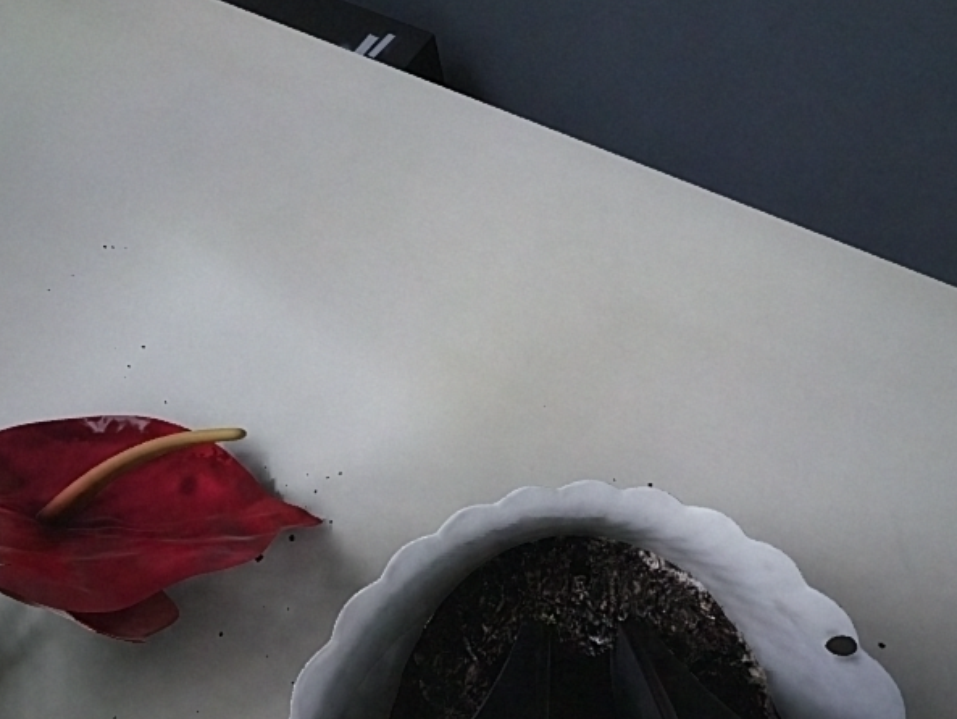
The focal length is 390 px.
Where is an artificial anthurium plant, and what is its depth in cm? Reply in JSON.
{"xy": [167, 509], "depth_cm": 13.9}
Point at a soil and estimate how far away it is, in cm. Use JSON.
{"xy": [567, 626], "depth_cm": 10.5}
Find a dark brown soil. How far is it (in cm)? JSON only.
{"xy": [709, 606], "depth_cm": 10.4}
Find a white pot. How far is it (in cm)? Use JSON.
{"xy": [341, 684], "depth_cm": 7.8}
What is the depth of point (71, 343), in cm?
19.0
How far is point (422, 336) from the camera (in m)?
0.190
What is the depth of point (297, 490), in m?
0.169
